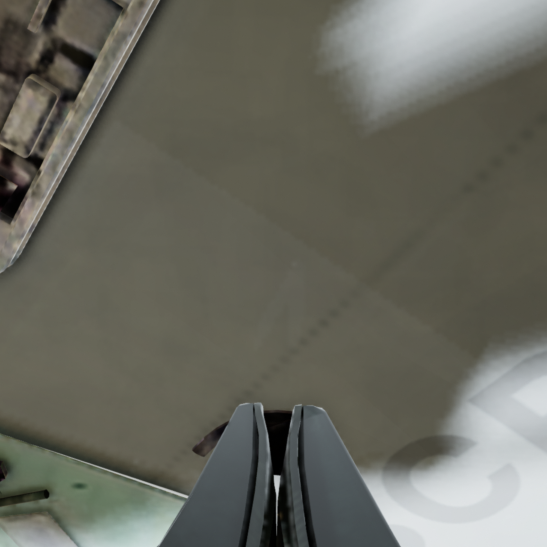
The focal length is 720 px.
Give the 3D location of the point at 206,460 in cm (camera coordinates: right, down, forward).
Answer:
(-1.5, 4.1, 15.7)

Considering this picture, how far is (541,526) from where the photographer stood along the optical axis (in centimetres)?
16.0

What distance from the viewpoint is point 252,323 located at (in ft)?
0.438

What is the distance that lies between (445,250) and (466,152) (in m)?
0.018

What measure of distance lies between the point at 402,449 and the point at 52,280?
7.8 cm

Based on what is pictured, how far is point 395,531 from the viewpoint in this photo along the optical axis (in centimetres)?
16.5

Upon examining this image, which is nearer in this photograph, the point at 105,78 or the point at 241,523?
the point at 241,523

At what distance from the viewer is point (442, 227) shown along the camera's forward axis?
0.389ft

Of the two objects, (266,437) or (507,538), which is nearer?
(266,437)

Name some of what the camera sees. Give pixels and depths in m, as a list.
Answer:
- dark grey rod [26, 496]: 0.164 m

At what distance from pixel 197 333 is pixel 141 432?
0.032m

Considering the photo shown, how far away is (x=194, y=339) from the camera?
0.450 feet

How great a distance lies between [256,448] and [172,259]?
5.0 centimetres

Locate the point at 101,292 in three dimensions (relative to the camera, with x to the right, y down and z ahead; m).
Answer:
(-0.032, 0.003, 0.132)

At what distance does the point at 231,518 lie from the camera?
0.069 metres

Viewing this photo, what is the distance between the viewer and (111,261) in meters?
0.128

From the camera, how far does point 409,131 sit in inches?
4.31

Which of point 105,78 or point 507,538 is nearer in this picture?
point 105,78
